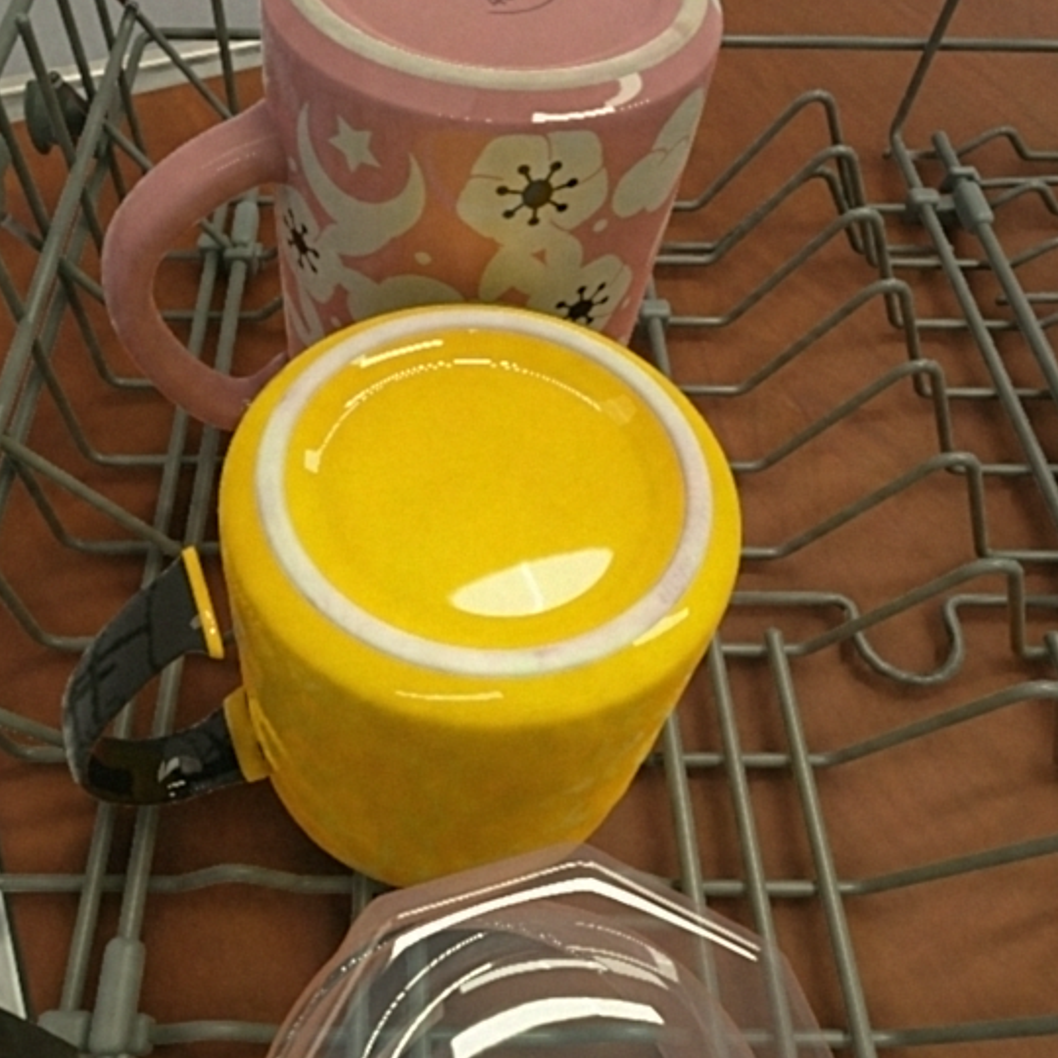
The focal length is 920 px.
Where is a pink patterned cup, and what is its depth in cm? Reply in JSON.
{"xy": [480, 18], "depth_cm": 15.7}
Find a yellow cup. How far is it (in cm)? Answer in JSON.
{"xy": [496, 594], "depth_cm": 13.2}
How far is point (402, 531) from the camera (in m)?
0.137
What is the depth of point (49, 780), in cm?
21.5
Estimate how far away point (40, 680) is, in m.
0.228
